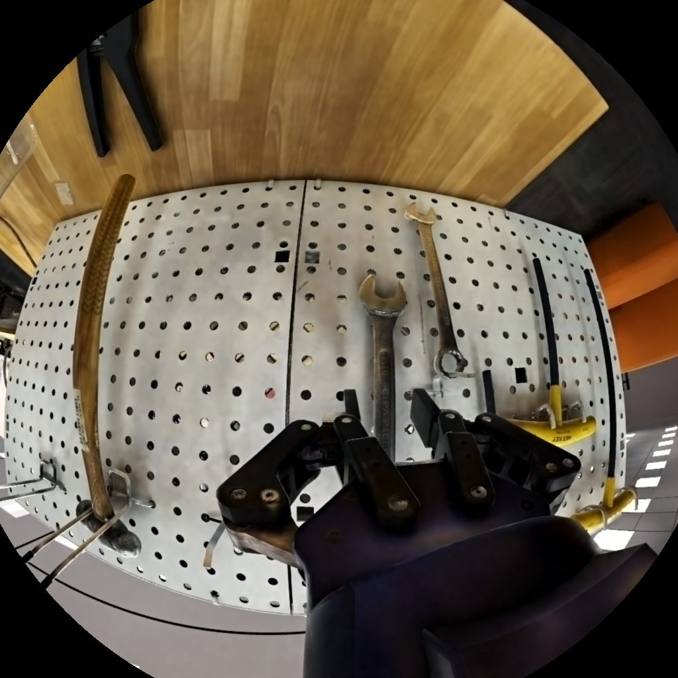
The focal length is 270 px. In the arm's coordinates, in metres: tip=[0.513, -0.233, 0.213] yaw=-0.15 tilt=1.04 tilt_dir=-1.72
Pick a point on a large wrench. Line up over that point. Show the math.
Large wrench: pixel (385, 317)
Spot straight below the gripper: (367, 168)
Gap right in the picture ≈ 0.004 m
Gap up in the picture ≈ -0.004 m
Picture right, in the arm's axes = (cos(yaw), sin(yaw)) = (cos(-0.15), sin(-0.15)) = (0.989, -0.149)
Picture up, in the arm's axes = (-sin(yaw), cos(yaw)) = (0.149, 0.989)
Move = gap right × picture right + gap up × picture up = 0.004 × (0.989, -0.149) + (-0.004) × (0.149, 0.989) = (0.003, -0.005) m
Target = tip + move = (0.513, -0.233) + (0.003, -0.005) = (0.516, -0.238) m
Distance to move = √(0.003² + (-0.005)²) = 0.006 m
Lined up before moving (within 0.02 m)? 0.006 < 0.02, so yes
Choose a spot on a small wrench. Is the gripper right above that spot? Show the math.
Small wrench: pixel (445, 346)
Spot straight below the gripper: (367, 168)
Gap right in the picture ≈ 0.045 m
Gap up in the picture ≈ 0.002 m
Picture right, in the arm's axes = (cos(yaw), sin(yaw)) = (cos(-0.15), sin(-0.15)) = (0.989, -0.149)
Picture up, in the arm's axes = (-sin(yaw), cos(yaw)) = (0.149, 0.989)
Move = gap right × picture right + gap up × picture up = 0.045 × (0.989, -0.149) + 0.002 × (0.149, 0.989) = (0.045, -0.005) m
Target = tip + move = (0.513, -0.233) + (0.045, -0.005) = (0.558, -0.238) m
Distance to move = √(0.045² + (-0.005)²) = 0.045 m
Lined up (within 0.02 m)? 0.045 ≥ 0.02, so no
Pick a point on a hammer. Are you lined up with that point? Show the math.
Hammer: pixel (126, 182)
Spot straight below the gripper: (367, 168)
Gap right in the picture ≈ -0.211 m
Gap up in the picture ≈ 0.066 m, after correcting for the viewing angle (in raw pixels, the point is below the landing spot)
Picture right, in the arm's axes = (cos(yaw), sin(yaw)) = (cos(-0.15), sin(-0.15)) = (0.989, -0.149)
Picture up, in the arm's axes = (-sin(yaw), cos(yaw)) = (0.149, 0.989)
Move = gap right × picture right + gap up × picture up = -0.211 × (0.989, -0.149) + 0.066 × (0.149, 0.989) = (-0.199, 0.097) m
Target = tip + move = (0.513, -0.233) + (-0.199, 0.097) = (0.314, -0.136) m
Distance to move = √((-0.199)² + 0.097²) = 0.221 m
Lined up (within 0.02 m)? 0.221 ≥ 0.02, so no
